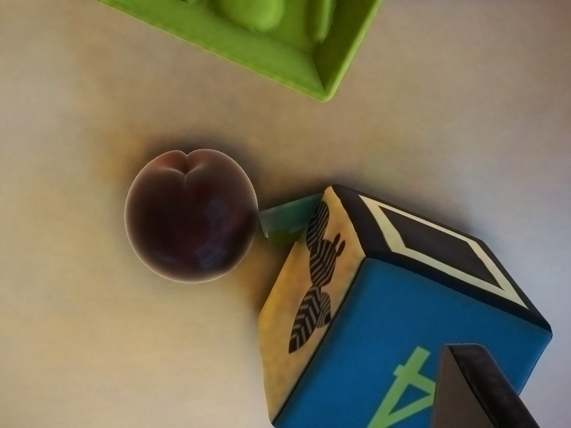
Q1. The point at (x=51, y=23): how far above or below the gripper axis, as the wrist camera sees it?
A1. Up by 3.3 centimeters.

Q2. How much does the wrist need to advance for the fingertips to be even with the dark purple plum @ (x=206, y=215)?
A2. Approx. 15.0 centimeters.

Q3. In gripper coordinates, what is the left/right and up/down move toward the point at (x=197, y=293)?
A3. Left by 0.2 centimeters; down by 9.0 centimeters.

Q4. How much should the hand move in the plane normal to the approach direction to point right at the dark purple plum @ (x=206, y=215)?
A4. Right by 0.1 centimeters; down by 3.0 centimeters.

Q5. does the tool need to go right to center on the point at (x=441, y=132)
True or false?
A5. True.

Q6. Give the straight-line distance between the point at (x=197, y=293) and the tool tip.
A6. Approx. 22.2 centimeters.

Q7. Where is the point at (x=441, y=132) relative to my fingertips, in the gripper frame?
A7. Right by 10.3 centimeters; down by 1.3 centimeters; forward by 20.3 centimeters.

